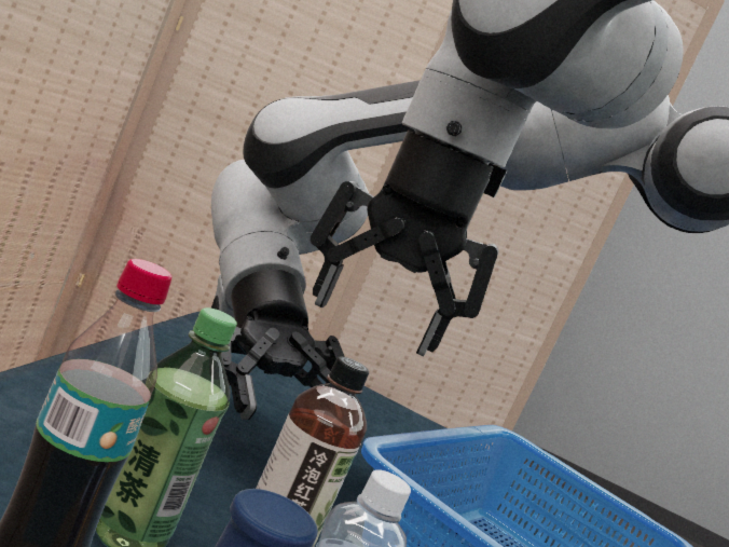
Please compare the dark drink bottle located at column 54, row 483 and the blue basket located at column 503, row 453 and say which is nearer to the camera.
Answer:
the dark drink bottle
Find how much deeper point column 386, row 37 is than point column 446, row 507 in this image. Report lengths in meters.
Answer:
about 0.916m
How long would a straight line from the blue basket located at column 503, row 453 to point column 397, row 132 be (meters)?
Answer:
about 0.441m
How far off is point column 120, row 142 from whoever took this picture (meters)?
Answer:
about 1.694m
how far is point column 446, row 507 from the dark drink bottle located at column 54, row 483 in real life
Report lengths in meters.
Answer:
about 0.359m
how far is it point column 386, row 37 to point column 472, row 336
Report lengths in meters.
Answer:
about 0.662m
